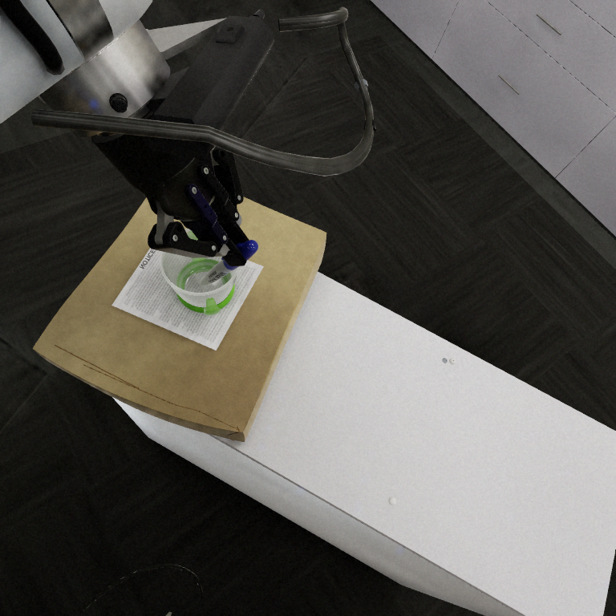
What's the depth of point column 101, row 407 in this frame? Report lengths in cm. About 116.7 cm.
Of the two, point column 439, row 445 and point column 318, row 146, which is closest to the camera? The nearer one is point column 439, row 445.
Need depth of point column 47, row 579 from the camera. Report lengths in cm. Roughly 99.2 cm.
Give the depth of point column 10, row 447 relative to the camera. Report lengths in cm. Close to 109.0 cm.
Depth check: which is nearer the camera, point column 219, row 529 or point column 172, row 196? point column 172, row 196
